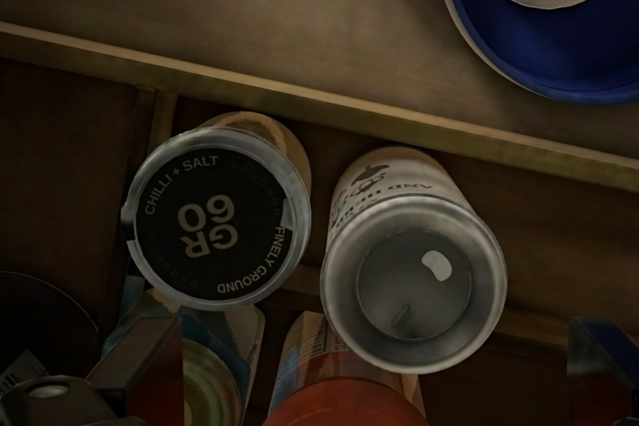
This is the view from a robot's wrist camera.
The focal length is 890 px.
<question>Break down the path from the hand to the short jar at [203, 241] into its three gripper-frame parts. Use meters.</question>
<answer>0.049 to the left, 0.003 up, 0.097 forward</answer>
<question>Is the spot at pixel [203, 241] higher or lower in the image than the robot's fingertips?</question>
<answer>Higher</answer>
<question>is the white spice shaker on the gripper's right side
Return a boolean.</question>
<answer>True</answer>
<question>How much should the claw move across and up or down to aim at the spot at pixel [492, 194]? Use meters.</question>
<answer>0.048 to the right, 0.004 up</answer>
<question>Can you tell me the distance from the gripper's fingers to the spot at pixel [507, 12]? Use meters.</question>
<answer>0.210</answer>
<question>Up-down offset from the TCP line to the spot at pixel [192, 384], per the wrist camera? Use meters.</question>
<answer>0.045 down</answer>
